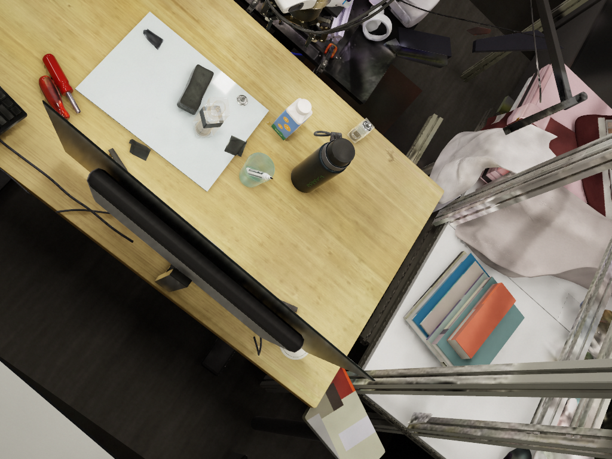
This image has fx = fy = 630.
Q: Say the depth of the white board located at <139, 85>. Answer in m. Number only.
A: 1.59
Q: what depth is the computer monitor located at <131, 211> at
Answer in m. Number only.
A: 1.12
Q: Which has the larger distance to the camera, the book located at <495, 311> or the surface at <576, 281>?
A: surface at <576, 281>
